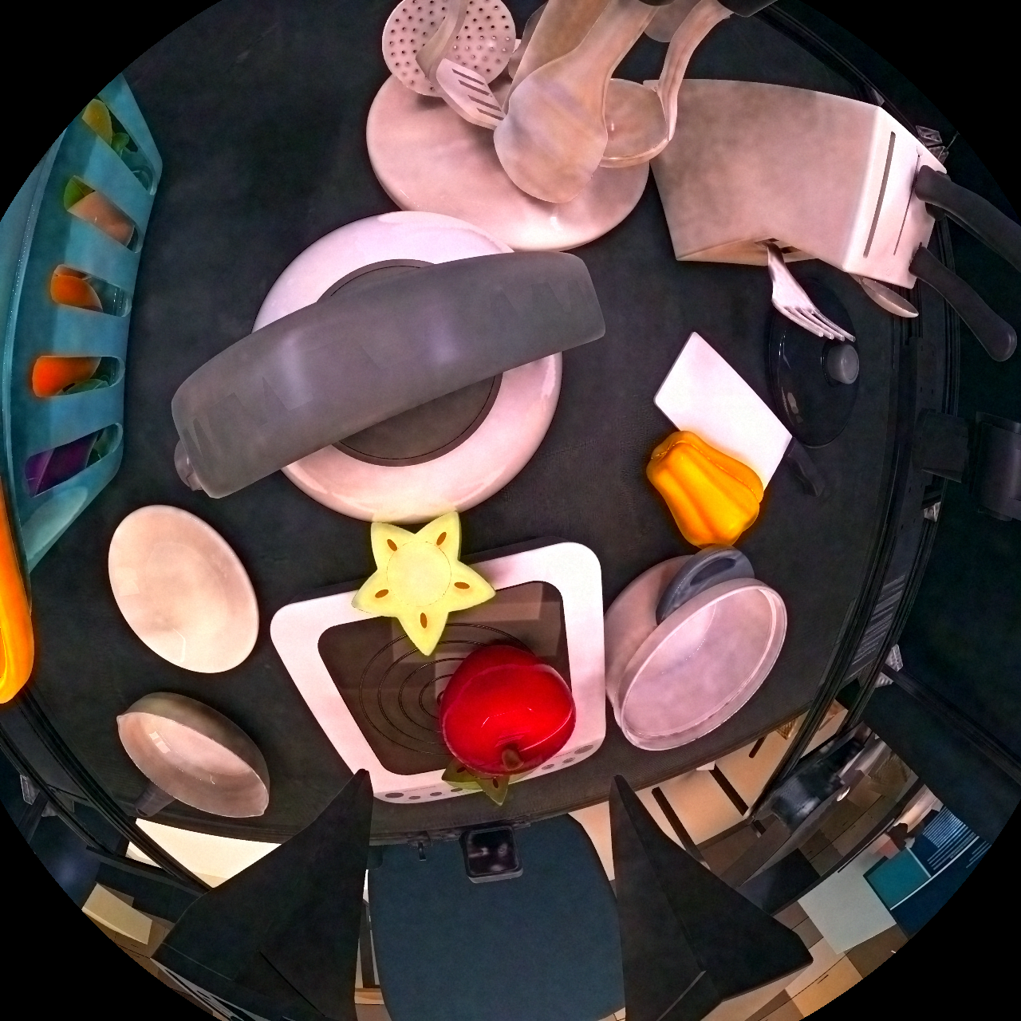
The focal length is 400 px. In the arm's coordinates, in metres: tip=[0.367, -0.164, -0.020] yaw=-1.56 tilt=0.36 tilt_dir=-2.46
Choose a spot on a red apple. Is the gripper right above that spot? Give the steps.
Red apple: pixel (514, 681)
Where the gripper would land: (474, 727)
Error right in the picture ≈ 0.017 m
Error up in the picture ≈ 0.012 m
Picture right, in the arm's axes = (cos(yaw), sin(yaw)) = (cos(-1.56), sin(-1.56)) = (0.011, -1.000)
Picture up, in the arm's axes = (-sin(yaw), cos(yaw)) = (1.000, 0.011)
Move = error right · picture right + error up · picture up = 0.017 · (0.011, -1.000) + 0.012 · (1.000, 0.011) = (0.012, -0.017) m
Target = tip + move = (0.367, -0.164) + (0.012, -0.017) = (0.379, -0.181) m
Distance to move = √(0.012² + (-0.017)²) = 0.021 m
Lined up (within 0.02 m)? 0.021 ≥ 0.02, so no
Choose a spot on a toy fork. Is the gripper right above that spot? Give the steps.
Toy fork: pixel (795, 304)
Where the gripper would land: (474, 727)
Error right in the picture ≈ 0.129 m
Error up in the picture ≈ 0.152 m
Picture right, in the arm's axes = (cos(yaw), sin(yaw)) = (cos(-1.56), sin(-1.56)) = (0.011, -1.000)
Picture up, in the arm's axes = (-sin(yaw), cos(yaw)) = (1.000, 0.011)
Move = error right · picture right + error up · picture up = 0.129 · (0.011, -1.000) + 0.152 · (1.000, 0.011) = (0.153, -0.127) m
Target = tip + move = (0.367, -0.164) + (0.153, -0.127) = (0.520, -0.291) m
Distance to move = √(0.153² + (-0.127)²) = 0.199 m
Lined up (within 0.02 m)? 0.199 ≥ 0.02, so no
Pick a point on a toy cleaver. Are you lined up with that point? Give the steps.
Toy cleaver: pixel (715, 401)
Where the gripper would land: (474, 727)
Error right in the picture ≈ 0.147 m
Error up in the picture ≈ 0.106 m
Picture right, in the arm's axes = (cos(yaw), sin(yaw)) = (cos(-1.56), sin(-1.56)) = (0.011, -1.000)
Picture up, in the arm's axes = (-sin(yaw), cos(yaw)) = (1.000, 0.011)
Move = error right · picture right + error up · picture up = 0.147 · (0.011, -1.000) + 0.106 · (1.000, 0.011) = (0.108, -0.146) m
Target = tip + move = (0.367, -0.164) + (0.108, -0.146) = (0.475, -0.310) m
Distance to move = √(0.108² + (-0.146)²) = 0.182 m
Lined up (within 0.02 m)? 0.182 ≥ 0.02, so no
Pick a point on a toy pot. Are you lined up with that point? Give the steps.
Toy pot: pixel (712, 636)
Where the gripper would land: (474, 727)
Error right in the picture ≈ 0.176 m
Error up in the picture ≈ -0.052 m (as if seen from straight overhead; perspective puts the point's pixel above the landing spot)
Picture right, in the arm's axes = (cos(yaw), sin(yaw)) = (cos(-1.56), sin(-1.56)) = (0.011, -1.000)
Picture up, in the arm's axes = (-sin(yaw), cos(yaw)) = (1.000, 0.011)
Move = error right · picture right + error up · picture up = 0.176 · (0.011, -1.000) + (-0.052) · (1.000, 0.011) = (-0.050, -0.177) m
Target = tip + move = (0.367, -0.164) + (-0.050, -0.177) = (0.317, -0.341) m
Distance to move = √((-0.050)² + (-0.177)²) = 0.184 m
Lined up (within 0.02 m)? 0.184 ≥ 0.02, so no
